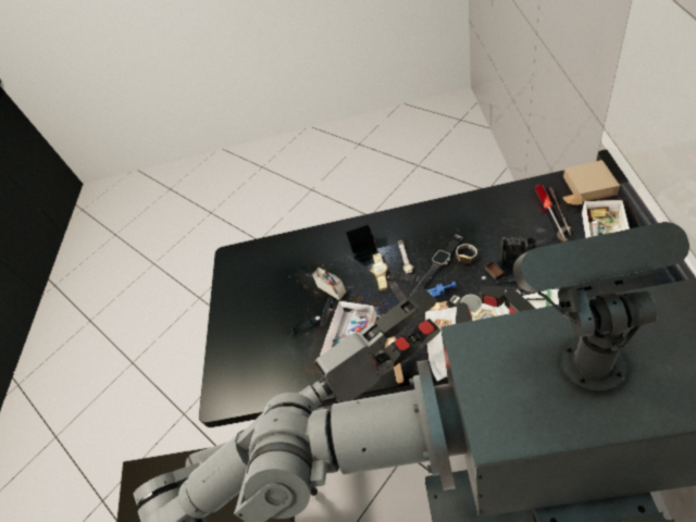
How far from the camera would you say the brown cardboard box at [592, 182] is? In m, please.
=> It's roughly 1.46 m from the lens.
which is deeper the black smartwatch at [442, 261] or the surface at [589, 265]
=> The black smartwatch at [442, 261] is more distant.
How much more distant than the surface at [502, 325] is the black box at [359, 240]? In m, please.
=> 0.84 m behind.
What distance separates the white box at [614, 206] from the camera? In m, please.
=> 1.41 m from the camera.
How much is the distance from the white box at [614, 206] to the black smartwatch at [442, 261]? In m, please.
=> Just about 0.50 m.
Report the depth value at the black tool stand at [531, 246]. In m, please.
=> It's roughly 1.32 m from the lens.
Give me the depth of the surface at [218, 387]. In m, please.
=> Roughly 1.35 m.
